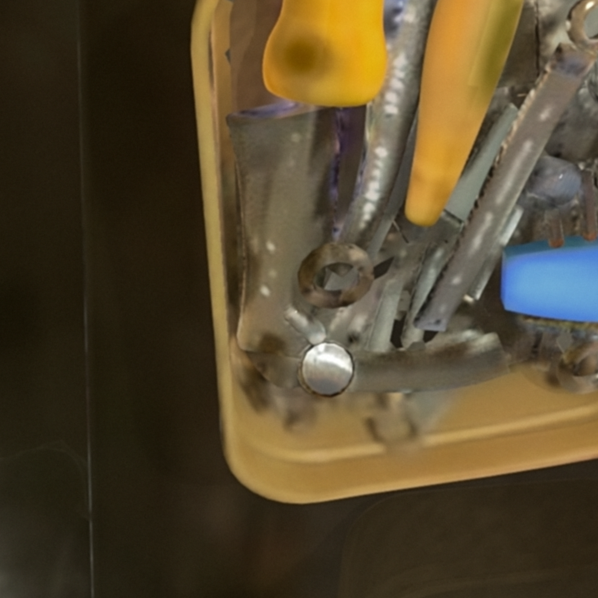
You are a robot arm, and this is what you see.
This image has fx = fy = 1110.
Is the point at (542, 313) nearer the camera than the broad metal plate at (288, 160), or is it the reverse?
broad metal plate at (288, 160)
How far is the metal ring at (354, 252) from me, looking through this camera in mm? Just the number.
312
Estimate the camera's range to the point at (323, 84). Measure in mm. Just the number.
266
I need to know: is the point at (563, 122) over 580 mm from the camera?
No.
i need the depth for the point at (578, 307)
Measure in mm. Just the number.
347
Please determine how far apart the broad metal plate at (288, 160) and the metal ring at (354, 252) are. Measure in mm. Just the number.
33
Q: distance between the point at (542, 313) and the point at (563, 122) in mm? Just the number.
61
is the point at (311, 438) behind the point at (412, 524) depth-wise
No.
